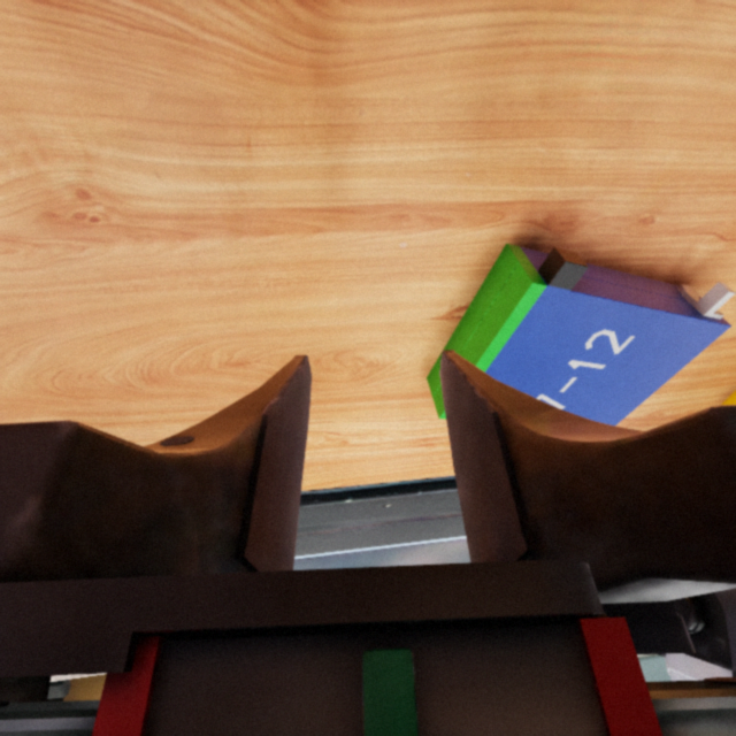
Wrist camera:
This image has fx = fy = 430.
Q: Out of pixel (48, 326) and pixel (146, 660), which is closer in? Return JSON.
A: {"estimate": "pixel (146, 660)"}
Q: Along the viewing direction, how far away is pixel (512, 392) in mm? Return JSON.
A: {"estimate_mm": 98}
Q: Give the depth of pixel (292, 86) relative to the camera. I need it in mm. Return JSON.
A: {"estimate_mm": 165}
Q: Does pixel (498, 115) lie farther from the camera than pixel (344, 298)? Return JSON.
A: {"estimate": false}
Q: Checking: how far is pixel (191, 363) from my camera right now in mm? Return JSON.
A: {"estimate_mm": 262}
